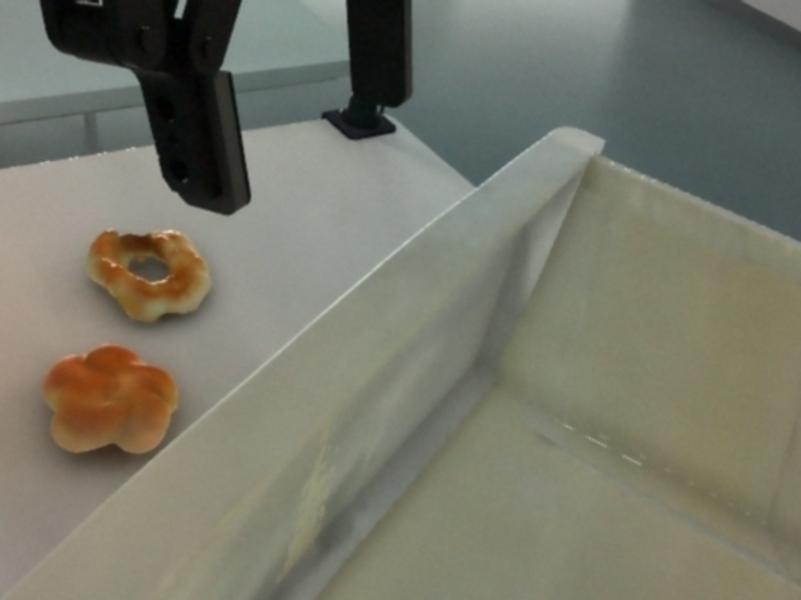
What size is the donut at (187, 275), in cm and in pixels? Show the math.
Physical size ~ 9.9 cm
Edges: (88, 275), (210, 275)
Size in pixels = 210 - 88 = 122 px
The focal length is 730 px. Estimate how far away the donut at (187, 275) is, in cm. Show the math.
Distance from the camera = focal length * physical size / size in pixels = 730 * 9.9 / 122 = 59.2 cm
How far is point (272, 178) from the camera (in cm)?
79.3
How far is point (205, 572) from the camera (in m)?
0.21
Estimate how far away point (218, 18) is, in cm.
17.0
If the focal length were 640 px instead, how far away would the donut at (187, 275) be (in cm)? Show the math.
Distance from the camera = focal length * physical size / size in pixels = 640 * 9.9 / 122 = 51.9 cm
